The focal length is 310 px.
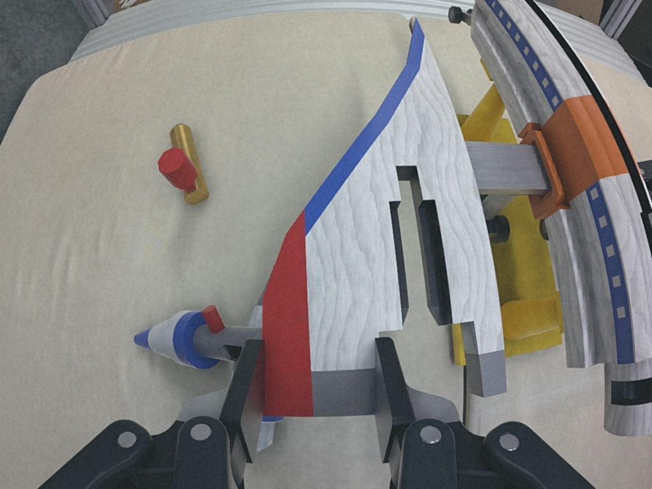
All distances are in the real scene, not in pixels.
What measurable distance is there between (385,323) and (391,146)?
69 mm

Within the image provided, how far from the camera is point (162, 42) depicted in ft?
1.008

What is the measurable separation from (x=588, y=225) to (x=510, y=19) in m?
0.120

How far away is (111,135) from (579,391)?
1.638ft

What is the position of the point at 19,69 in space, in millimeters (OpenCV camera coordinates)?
(-523, -298, 290)

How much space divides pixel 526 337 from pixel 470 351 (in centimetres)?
12.4

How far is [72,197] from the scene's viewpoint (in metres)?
0.243

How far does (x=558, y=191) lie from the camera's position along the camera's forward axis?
0.361 feet

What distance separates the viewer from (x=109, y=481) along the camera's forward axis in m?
0.043

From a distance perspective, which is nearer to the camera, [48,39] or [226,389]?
[226,389]

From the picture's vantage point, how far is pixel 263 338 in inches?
4.09

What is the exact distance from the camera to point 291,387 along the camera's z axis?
9.8 centimetres

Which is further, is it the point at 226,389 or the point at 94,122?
the point at 94,122

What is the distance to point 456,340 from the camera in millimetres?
190

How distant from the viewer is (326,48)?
28.5cm

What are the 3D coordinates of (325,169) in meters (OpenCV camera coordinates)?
(0.000, -0.058, 0.240)

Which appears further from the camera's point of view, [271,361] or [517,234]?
[517,234]
